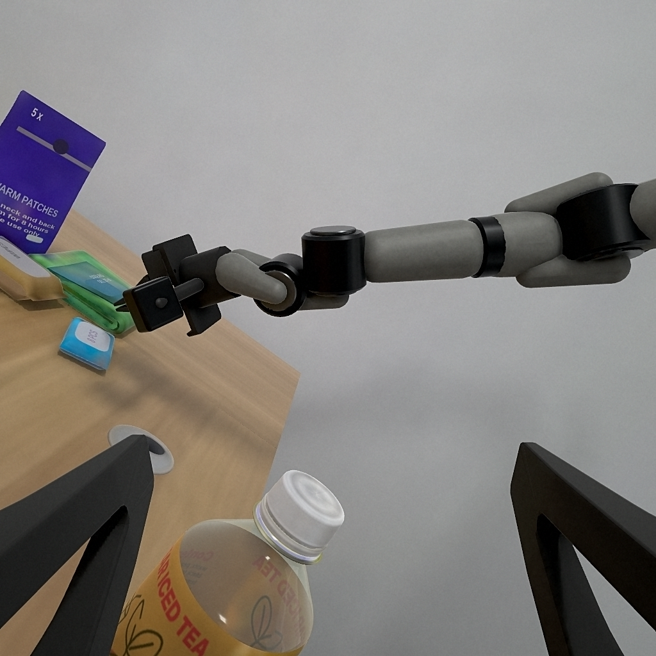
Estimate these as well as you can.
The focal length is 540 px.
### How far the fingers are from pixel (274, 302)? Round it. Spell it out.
forty-two centimetres

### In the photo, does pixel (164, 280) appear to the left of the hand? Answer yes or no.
yes

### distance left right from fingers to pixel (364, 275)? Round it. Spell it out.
right three centimetres

